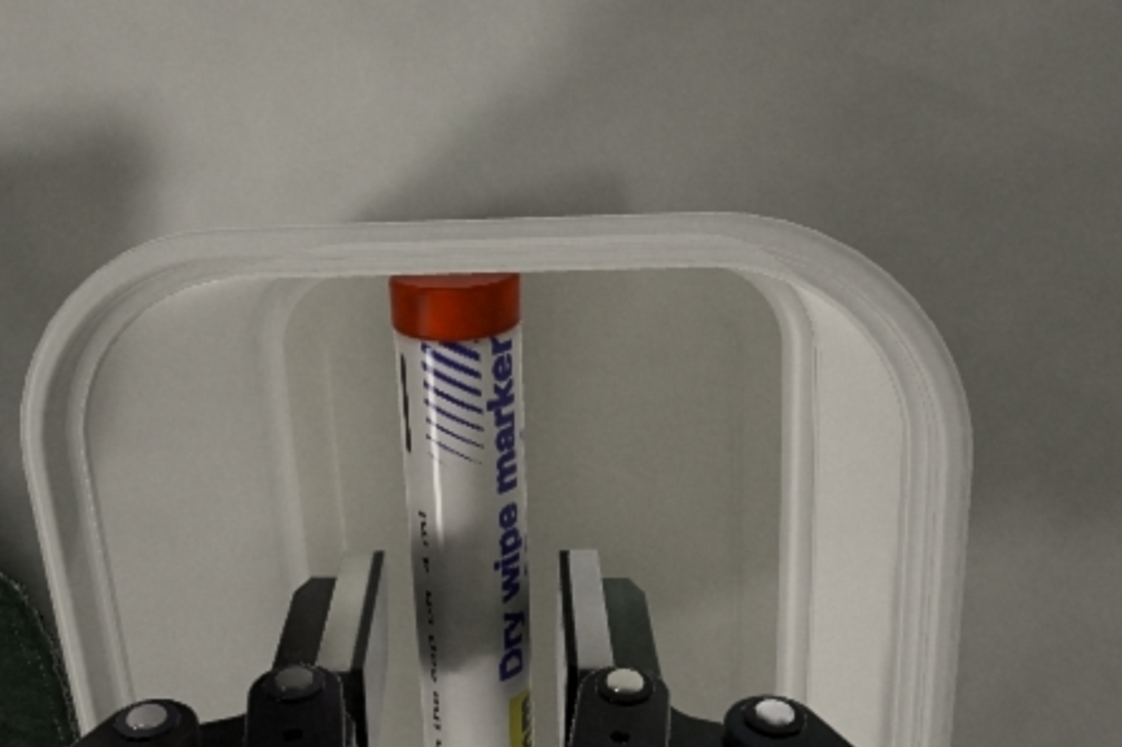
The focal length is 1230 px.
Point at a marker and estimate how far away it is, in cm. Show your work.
Pixel: (475, 591)
Edges: (411, 568), (526, 564)
Size in pixels = √((526 - 411)² + (568 - 564)²) = 115 px
Actual size ≈ 1.8 cm
Distance = focal length × actual size / size in pixels = 1230 × 1.8 / 115 = 19.3 cm
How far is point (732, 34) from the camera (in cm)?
16.8
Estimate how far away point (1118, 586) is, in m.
0.194
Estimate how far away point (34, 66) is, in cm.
18.2
